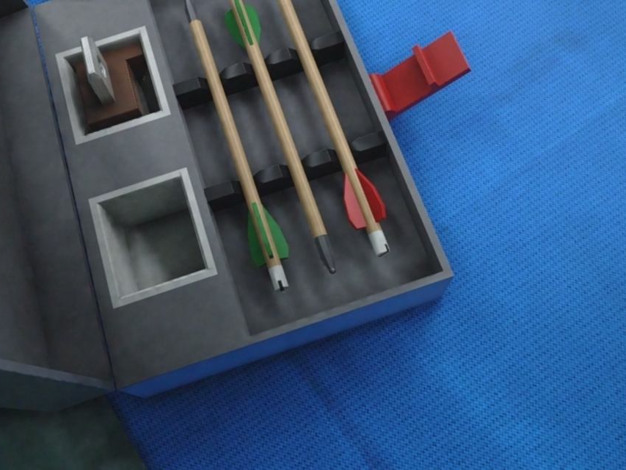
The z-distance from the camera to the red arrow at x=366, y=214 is 329mm.
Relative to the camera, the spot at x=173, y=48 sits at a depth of 388mm.
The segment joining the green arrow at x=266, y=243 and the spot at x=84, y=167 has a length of 110mm.
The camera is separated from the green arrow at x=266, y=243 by 319mm.
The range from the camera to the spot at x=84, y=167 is 342mm.
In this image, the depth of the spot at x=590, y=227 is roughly 363mm.
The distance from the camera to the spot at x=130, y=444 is 326mm.
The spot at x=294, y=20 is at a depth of 371mm.
